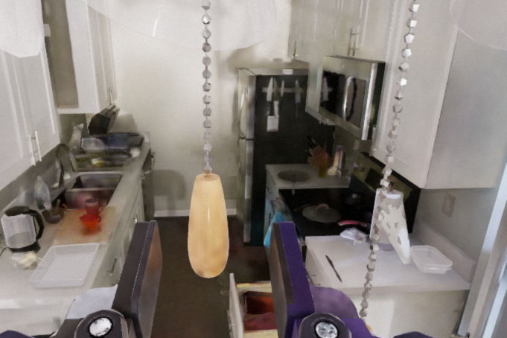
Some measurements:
How far must the jaws travel forward to reach the level of pixel [193, 231]?

about 0.7 centimetres

how far do the fingers have to go forward to get to pixel [205, 43]

about 2.6 centimetres

how far in front of the tool tip is pixel [203, 204], along the approach

about 0.9 centimetres

Where does pixel [203, 204] sit laterally compared with the fingertips?

0.5 centimetres left

Within 4.8 centimetres, is the end effector aimed at pixel [205, 43]? (Y/N)

N

